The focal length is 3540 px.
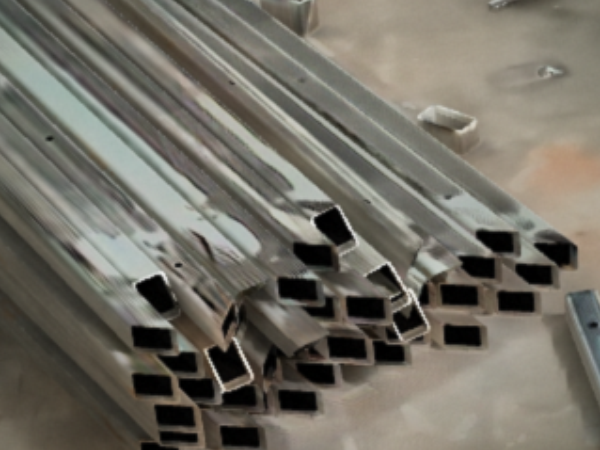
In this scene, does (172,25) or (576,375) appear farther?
(172,25)

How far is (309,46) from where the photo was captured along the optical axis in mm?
1787

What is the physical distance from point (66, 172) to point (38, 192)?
19mm

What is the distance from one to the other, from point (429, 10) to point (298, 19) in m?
0.070

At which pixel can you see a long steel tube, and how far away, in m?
(183, 273), 1.526 m

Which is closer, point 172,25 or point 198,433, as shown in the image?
point 198,433

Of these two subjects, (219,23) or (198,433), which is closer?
(198,433)

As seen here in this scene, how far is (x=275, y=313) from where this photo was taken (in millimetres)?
1521

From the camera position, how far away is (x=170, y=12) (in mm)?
1799

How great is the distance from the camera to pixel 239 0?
6.005 ft

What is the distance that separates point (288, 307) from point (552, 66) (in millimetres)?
306

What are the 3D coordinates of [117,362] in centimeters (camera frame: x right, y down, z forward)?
(-7.8, 5.8, 150.8)

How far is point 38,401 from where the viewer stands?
159.2 centimetres

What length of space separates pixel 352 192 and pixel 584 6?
27.8cm

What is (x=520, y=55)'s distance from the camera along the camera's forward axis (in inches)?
70.37

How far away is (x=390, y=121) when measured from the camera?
1.721 meters

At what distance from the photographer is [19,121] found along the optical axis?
164.1cm

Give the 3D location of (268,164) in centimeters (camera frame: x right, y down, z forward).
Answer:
(-1.4, -2.7, 158.9)
